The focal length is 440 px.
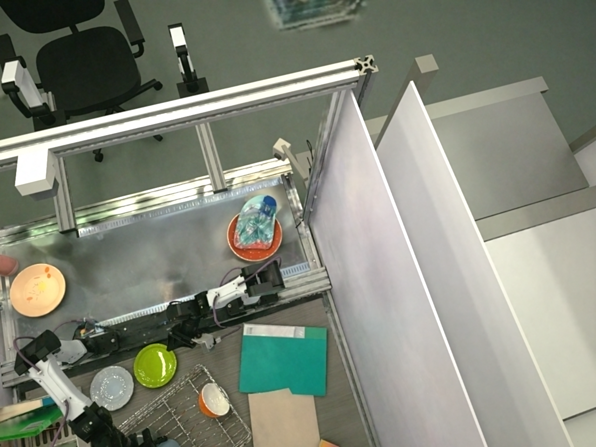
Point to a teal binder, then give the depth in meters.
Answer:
(267, 358), 1.626 meters

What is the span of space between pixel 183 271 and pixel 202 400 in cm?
49.1

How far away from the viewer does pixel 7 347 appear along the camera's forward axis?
1600 mm

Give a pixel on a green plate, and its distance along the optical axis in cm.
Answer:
(157, 374), 159.5 cm

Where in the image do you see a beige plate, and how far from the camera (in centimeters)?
(44, 284), 166.8 centimeters

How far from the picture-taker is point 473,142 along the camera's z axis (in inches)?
76.84

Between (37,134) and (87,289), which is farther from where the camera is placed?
(87,289)

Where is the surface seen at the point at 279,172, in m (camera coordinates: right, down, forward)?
(-0.080, -0.217, 1.864)

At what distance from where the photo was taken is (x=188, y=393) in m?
1.587

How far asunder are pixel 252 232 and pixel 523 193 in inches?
46.40

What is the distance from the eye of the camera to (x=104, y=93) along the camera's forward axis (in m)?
2.245

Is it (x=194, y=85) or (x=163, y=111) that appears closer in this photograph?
(x=163, y=111)

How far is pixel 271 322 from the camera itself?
1.677 metres

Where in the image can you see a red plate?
[255,252]

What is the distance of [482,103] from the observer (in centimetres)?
201.7

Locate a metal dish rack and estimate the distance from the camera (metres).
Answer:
(232,407), 1.503 metres

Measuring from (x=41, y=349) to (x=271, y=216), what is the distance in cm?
89.4

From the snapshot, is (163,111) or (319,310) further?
(319,310)

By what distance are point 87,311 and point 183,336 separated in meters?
0.452

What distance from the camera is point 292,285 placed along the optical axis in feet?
5.651

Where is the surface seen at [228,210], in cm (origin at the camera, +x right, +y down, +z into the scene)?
(-28.6, -5.3, 179.9)

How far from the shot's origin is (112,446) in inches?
45.65
